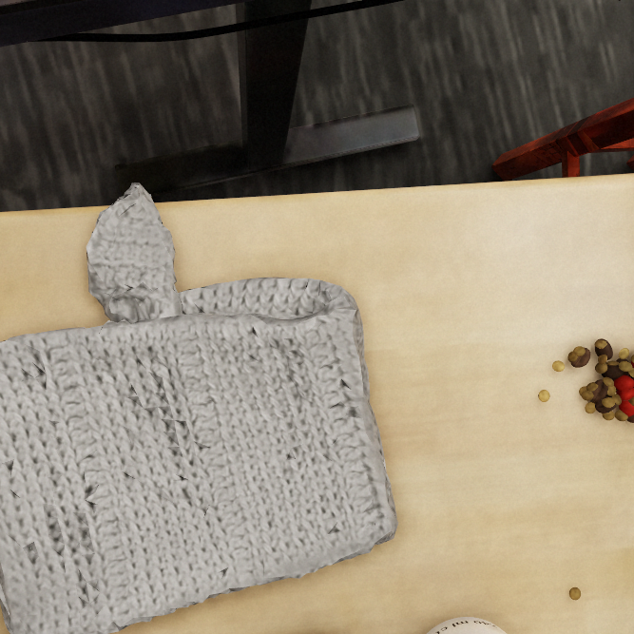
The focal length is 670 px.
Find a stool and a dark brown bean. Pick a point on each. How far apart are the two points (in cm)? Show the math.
Stool: pixel (624, 133), depth: about 91.8 cm
Dark brown bean: pixel (599, 389), depth: about 32.1 cm
Offset in the image plane: about 45.6 cm
Depth offset = 91.8 - 32.1 = 59.7 cm
Distance = sqrt(offset in the image plane^2 + depth offset^2) = sqrt(45.6^2 + 59.7^2) = 75.1 cm
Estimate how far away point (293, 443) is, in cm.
31.3
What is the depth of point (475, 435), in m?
0.324
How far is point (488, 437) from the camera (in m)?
0.325
